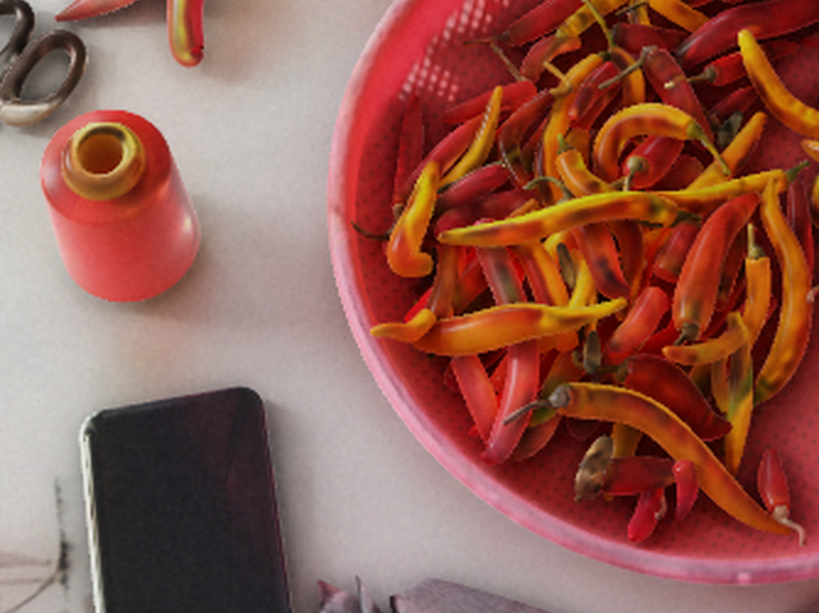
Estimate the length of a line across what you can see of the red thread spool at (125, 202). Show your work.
Actual size ≈ 5.8 cm
Edge pixels: (54, 226), (183, 183)
Apparent size = √((183 − 54)² + (226 − 183)²) = 136 px
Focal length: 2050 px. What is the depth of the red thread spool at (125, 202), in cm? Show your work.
Distance = focal length × actual size / apparent size = 2050 × 5.8 / 136 = 87.4 cm
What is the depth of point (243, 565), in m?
0.89
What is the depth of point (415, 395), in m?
0.91
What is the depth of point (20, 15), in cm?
101.4
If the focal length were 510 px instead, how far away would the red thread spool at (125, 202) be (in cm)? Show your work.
Distance = focal length × actual size / apparent size = 510 × 5.8 / 136 = 21.8 cm
